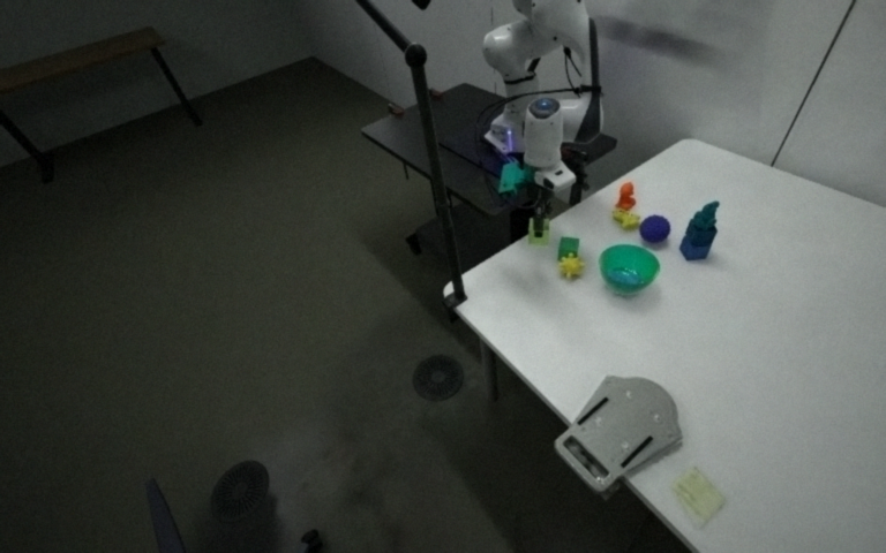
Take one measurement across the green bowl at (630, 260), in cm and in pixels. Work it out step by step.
True size: about 15.6 cm
Edges: (599, 269), (659, 269)
Size in the image = 659 - 599 = 60 px
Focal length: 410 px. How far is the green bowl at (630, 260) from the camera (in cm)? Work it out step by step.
Depth = focal length * true size / size in the image = 410 * 15.6 / 60 = 106.6 cm
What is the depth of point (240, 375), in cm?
189.2
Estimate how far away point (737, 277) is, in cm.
112.4
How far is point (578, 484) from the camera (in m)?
1.397
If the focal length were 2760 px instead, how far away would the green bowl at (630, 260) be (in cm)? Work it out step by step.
Depth = focal length * true size / size in the image = 2760 * 15.6 / 60 = 717.6 cm
